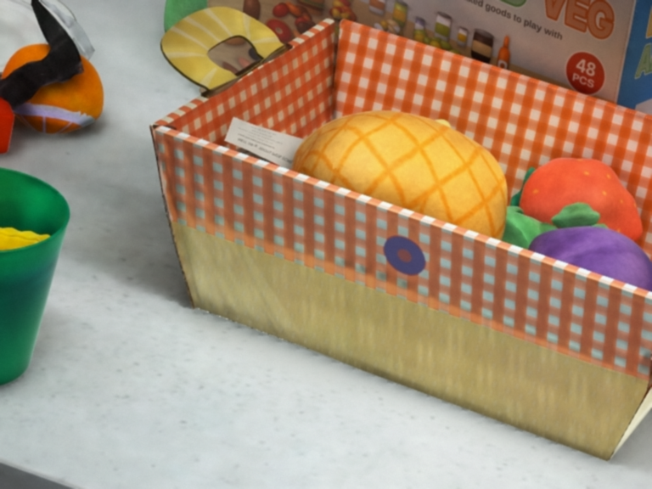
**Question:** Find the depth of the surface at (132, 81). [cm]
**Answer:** 129.1 cm

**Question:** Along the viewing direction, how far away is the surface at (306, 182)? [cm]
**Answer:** 97.4 cm

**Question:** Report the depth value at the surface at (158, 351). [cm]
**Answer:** 102.7 cm

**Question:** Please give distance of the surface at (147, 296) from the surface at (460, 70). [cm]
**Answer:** 20.1 cm

